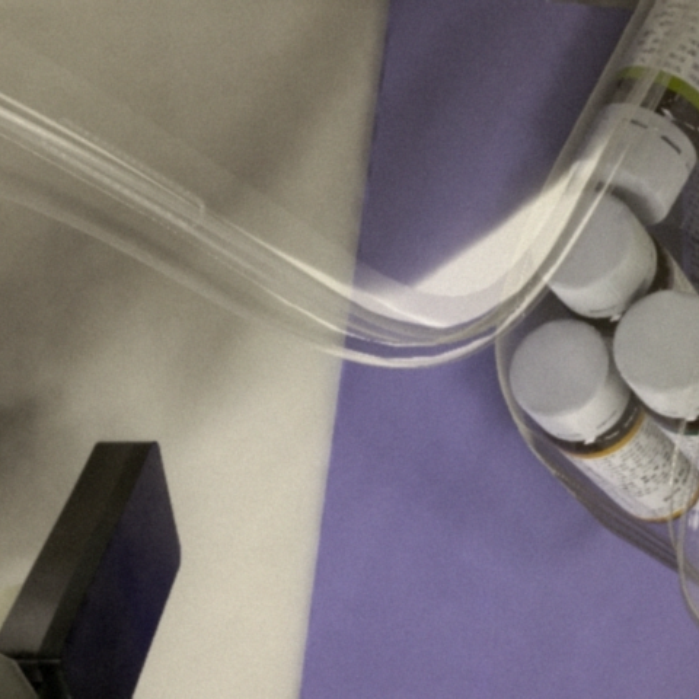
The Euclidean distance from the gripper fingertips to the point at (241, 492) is five centimetres.
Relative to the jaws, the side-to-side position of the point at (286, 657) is four centimetres to the left.
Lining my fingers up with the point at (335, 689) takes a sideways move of three centimetres to the left.
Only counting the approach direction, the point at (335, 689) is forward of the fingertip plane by two centimetres.
